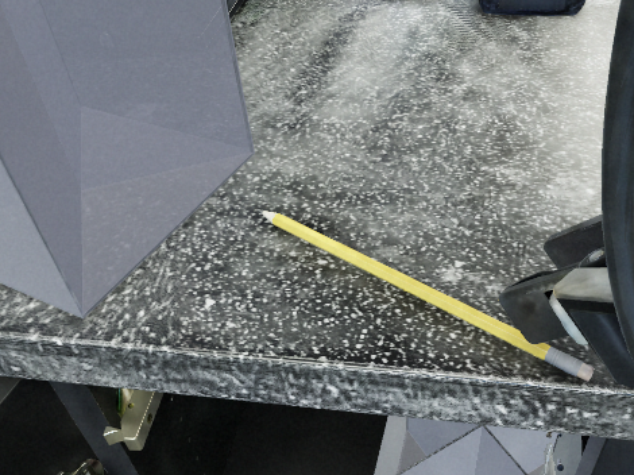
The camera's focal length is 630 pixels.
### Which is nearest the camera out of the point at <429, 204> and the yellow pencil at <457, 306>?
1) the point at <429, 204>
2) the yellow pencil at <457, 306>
2)

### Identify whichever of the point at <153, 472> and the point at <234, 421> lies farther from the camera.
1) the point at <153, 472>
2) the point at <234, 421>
2)

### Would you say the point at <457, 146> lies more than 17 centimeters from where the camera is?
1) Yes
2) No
1)

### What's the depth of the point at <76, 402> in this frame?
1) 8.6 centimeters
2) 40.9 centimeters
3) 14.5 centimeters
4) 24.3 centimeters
2)

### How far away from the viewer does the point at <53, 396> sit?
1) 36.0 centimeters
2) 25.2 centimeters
1)

